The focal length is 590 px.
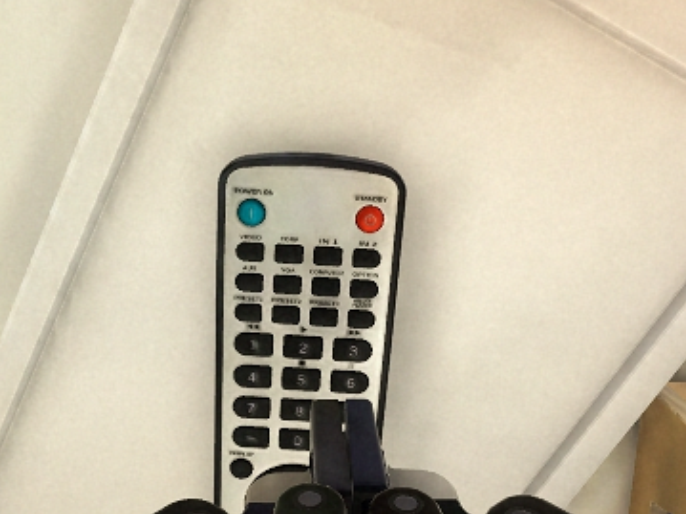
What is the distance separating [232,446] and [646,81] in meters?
0.157

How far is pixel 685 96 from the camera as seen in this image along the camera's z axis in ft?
0.563

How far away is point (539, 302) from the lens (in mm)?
187

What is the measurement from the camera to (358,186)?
153mm

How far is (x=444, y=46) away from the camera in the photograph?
168 mm

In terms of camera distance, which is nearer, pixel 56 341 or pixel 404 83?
pixel 404 83

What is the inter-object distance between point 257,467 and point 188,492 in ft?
0.162

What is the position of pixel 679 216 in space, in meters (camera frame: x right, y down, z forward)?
(0.099, -0.012, 0.180)

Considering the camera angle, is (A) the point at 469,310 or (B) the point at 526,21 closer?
(B) the point at 526,21

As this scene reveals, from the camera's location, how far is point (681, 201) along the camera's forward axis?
17.9cm

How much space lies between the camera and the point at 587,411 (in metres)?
0.196

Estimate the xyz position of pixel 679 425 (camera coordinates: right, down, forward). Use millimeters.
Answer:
(160, 81, 290)

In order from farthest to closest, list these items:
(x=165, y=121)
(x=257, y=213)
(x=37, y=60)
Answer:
(x=37, y=60), (x=165, y=121), (x=257, y=213)

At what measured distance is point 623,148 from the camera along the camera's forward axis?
175mm

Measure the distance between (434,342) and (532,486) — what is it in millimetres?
63

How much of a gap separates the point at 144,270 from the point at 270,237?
0.178ft

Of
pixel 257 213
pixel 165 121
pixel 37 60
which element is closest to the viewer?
pixel 257 213

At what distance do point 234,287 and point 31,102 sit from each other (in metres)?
0.200

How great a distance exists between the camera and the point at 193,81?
17.0 cm

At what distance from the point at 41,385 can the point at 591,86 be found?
0.198 metres

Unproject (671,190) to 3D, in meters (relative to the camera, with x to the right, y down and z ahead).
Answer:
(0.095, -0.019, 0.178)

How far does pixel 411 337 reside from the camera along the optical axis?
0.624 ft

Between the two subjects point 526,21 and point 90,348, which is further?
point 90,348
